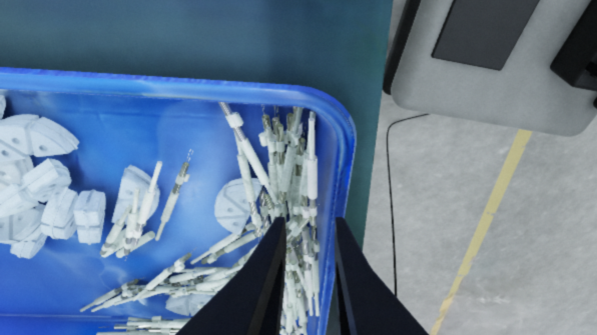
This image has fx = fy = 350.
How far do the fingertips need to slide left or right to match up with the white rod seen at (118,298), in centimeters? 14 cm to the left.
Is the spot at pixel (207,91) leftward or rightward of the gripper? Going by the photo, left.
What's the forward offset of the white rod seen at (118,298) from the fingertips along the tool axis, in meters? 0.05 m along the approach axis.
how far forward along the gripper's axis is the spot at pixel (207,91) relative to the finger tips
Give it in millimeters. 28 mm from the fingertips.
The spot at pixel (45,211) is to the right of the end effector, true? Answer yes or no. No
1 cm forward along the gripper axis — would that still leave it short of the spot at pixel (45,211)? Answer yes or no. Yes
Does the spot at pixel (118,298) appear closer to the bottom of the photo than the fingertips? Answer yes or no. Yes.
